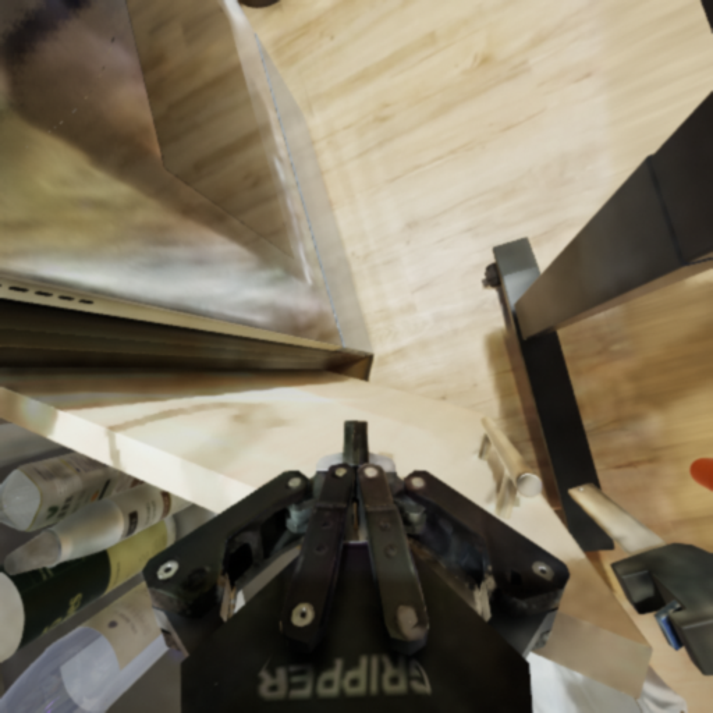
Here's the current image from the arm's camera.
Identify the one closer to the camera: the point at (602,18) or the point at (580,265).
The point at (580,265)

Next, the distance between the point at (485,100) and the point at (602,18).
Around 29.4 centimetres

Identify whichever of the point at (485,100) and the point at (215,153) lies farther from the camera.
The point at (485,100)

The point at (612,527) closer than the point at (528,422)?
Yep

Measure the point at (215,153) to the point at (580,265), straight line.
Around 42.9 centimetres

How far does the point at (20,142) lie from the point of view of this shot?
Around 18.1 centimetres

